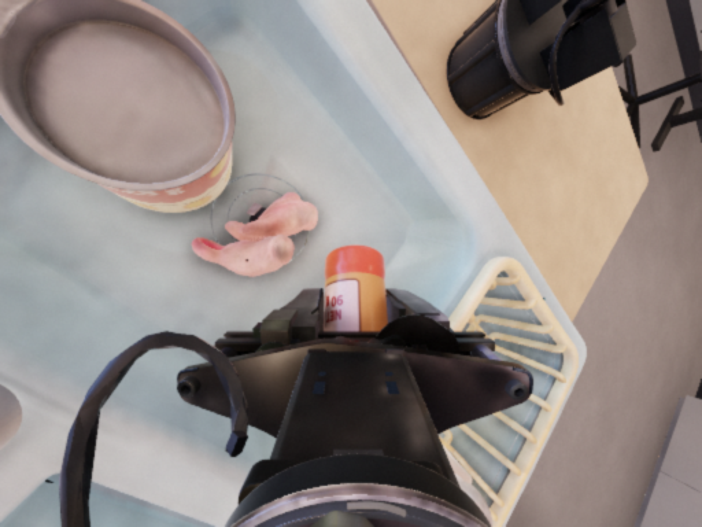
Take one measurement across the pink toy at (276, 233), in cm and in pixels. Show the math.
Actual size: about 6.3 cm
Opposite edges: (217, 263), (317, 213)
Size in the image = sqrt((317 - 217)^2 + (263 - 213)^2) = 112 px
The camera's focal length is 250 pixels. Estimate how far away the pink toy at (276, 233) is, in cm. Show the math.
Distance = focal length * actual size / size in the image = 250 * 6.3 / 112 = 14.1 cm
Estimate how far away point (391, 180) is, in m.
0.17
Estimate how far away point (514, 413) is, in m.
0.20
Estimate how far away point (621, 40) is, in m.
0.20
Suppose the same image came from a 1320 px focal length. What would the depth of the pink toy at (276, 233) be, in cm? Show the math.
Distance = focal length * actual size / size in the image = 1320 * 6.3 / 112 = 74.2 cm
